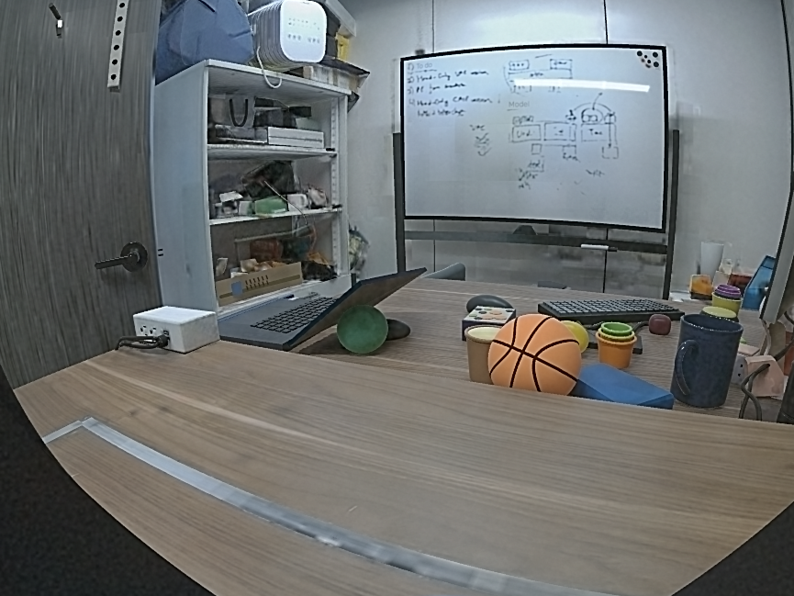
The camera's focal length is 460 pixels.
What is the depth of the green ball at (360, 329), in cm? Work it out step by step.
Physical size: about 8.0 cm
Opposite edges: (337, 329), (388, 329)
Apparent size = 388 - 337 = 51 px
Distance = focal length * physical size / apparent size = 460 * 8.0 / 51 = 72.2 cm
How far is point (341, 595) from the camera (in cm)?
22.4
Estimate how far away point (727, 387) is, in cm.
50.8
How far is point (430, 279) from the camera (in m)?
1.312
